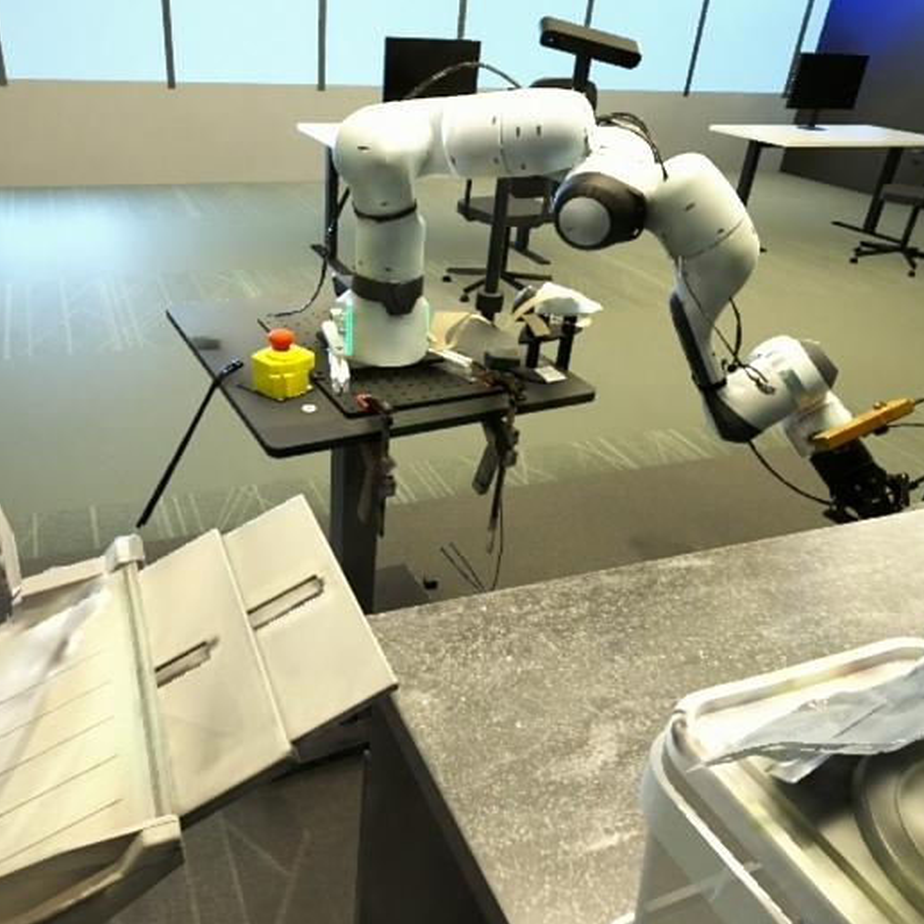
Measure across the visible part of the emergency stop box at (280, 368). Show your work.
True size: about 11.5 cm
Edge pixels: (255, 353), (314, 389)
Apparent size = sqrt((314 - 255)^2 + (389 - 353)^2) = 69 px
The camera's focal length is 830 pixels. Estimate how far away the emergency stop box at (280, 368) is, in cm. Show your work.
Distance = focal length * true size / apparent size = 830 * 11.5 / 69 = 138.3 cm
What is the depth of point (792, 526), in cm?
263.6
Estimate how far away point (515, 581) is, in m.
2.314
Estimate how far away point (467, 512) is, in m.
2.612
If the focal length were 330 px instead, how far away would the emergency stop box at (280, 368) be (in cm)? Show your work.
Distance = focal length * true size / apparent size = 330 * 11.5 / 69 = 55.0 cm
